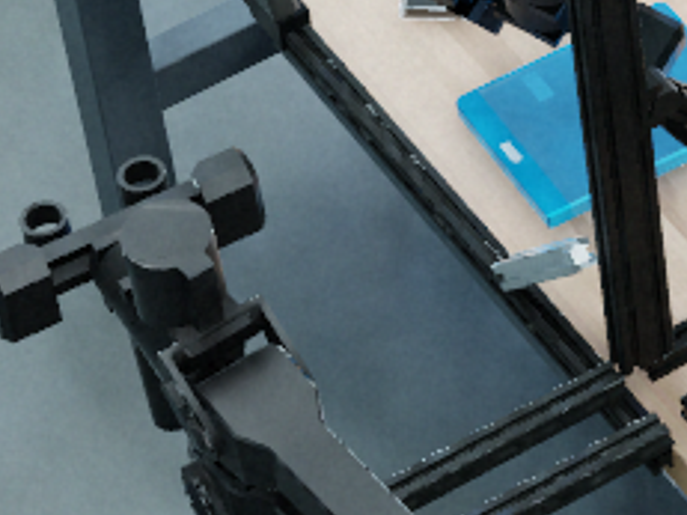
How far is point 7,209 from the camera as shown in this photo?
464.3 cm

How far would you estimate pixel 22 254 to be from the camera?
3279 mm

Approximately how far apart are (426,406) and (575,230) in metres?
0.916

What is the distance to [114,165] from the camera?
4489mm

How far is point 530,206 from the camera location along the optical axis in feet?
11.653

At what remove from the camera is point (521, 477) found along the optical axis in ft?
14.332

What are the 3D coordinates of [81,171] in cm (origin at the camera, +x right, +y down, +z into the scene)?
(-23.3, -7.7, 466.4)

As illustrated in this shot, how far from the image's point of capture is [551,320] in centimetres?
348.4

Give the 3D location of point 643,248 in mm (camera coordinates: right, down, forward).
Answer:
(192, -6, 3339)

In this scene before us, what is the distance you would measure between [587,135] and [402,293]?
1271mm

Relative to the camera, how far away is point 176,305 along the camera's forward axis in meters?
3.182

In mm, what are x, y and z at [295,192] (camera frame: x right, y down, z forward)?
(-42, -58, 4616)

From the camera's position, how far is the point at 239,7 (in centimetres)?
449.4

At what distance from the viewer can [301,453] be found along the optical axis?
315.0cm
